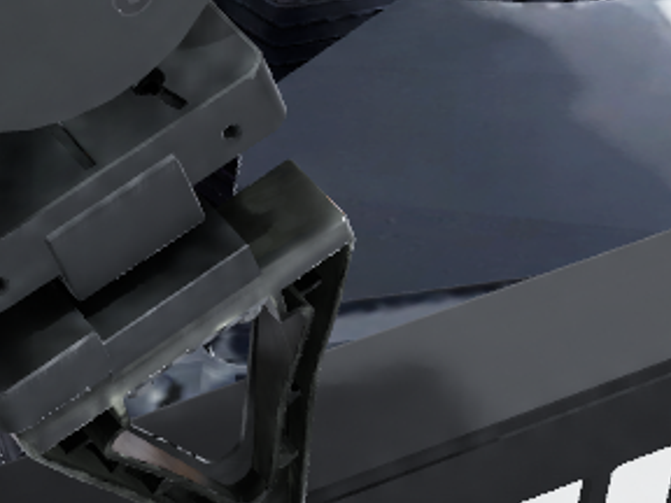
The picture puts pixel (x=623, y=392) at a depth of 76.3cm.
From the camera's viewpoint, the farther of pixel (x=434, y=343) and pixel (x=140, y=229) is pixel (x=434, y=343).
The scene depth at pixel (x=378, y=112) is 126.7cm.
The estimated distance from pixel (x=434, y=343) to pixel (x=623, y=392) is 3.8cm.
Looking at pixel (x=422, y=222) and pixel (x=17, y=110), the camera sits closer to pixel (x=17, y=110).
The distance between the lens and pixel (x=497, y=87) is 128.2cm.
